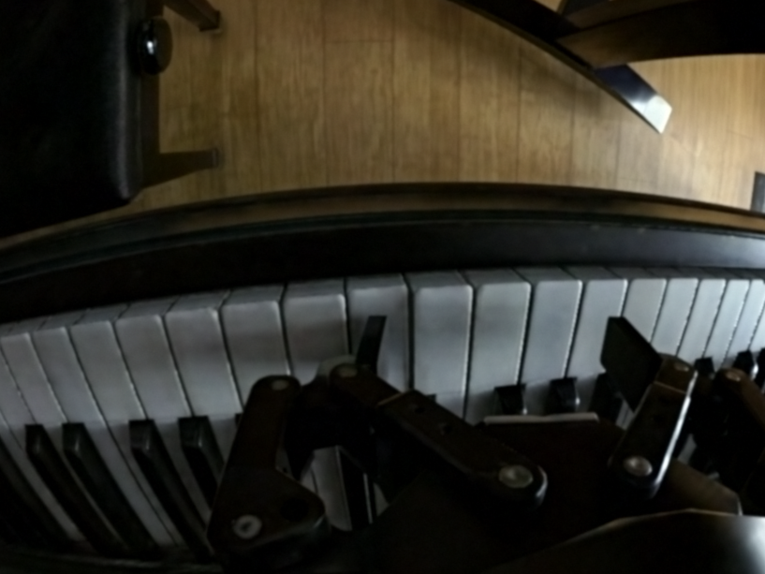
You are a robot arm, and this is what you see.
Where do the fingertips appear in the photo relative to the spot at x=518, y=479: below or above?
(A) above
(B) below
A
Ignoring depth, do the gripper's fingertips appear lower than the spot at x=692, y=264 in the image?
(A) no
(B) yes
B
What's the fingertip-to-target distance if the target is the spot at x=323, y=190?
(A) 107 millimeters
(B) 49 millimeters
A
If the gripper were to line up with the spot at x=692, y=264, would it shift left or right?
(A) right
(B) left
A
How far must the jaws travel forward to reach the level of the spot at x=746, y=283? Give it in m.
0.021 meters
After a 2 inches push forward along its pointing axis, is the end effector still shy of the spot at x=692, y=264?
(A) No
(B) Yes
A
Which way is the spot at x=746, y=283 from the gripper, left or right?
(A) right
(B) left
A
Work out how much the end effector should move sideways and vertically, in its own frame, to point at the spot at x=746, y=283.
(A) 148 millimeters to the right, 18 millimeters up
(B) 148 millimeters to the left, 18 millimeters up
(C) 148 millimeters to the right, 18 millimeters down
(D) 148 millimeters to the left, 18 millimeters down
A
